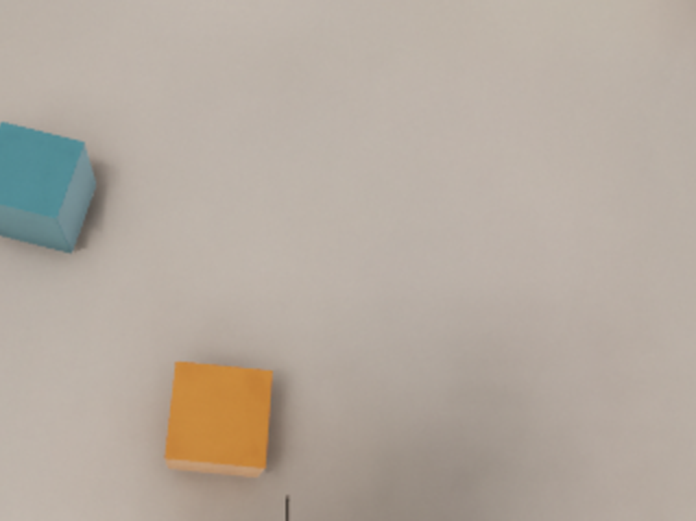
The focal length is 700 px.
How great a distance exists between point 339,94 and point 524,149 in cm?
10.2

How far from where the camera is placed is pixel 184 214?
34.6 cm

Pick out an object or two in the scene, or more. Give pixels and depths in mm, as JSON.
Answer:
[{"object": "orange block", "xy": [201, 430], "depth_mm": 268}]

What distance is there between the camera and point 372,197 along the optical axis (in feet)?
1.218

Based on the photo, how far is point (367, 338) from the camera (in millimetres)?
341

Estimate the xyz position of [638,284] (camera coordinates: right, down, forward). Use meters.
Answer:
(0.139, 0.014, 0.381)

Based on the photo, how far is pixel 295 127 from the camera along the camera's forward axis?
37.8cm

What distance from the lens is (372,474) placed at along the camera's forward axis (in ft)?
1.037

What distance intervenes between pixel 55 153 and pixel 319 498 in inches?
7.68

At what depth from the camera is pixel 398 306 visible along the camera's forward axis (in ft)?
1.150

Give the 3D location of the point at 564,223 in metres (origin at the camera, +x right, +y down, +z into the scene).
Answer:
(0.105, -0.017, 0.387)

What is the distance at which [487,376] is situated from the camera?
0.346 m

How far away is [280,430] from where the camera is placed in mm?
315
